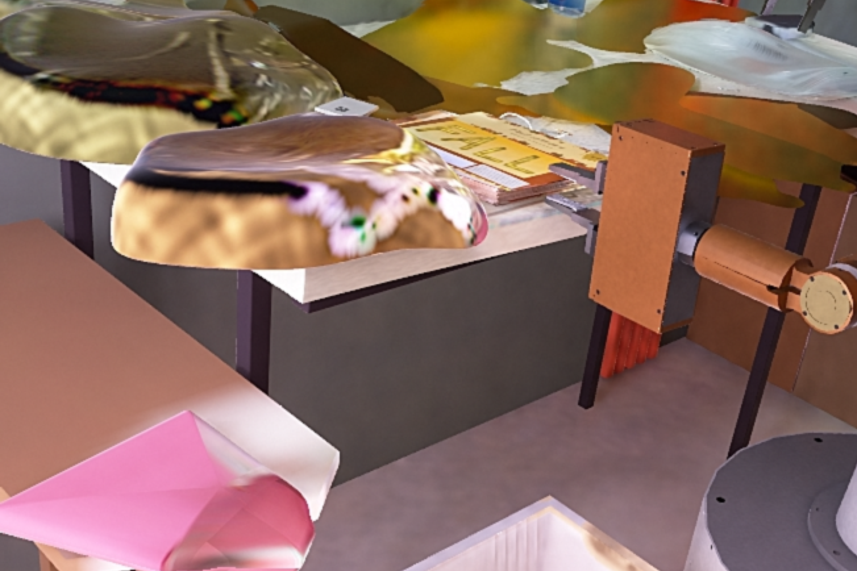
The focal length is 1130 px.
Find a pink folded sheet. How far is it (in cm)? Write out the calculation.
Location: (188, 509)
Endpoints: (5, 500), (297, 489)
Span in the image = √((297 − 5)² + (500 − 489)²) = 292 px
True span ≈ 21.0 cm
Distance from the camera = focal length × true span / span in the image = 1130 × 21.0 / 292 = 81.3 cm
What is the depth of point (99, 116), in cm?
94.8
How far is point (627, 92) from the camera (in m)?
1.382
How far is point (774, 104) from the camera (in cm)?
141.2
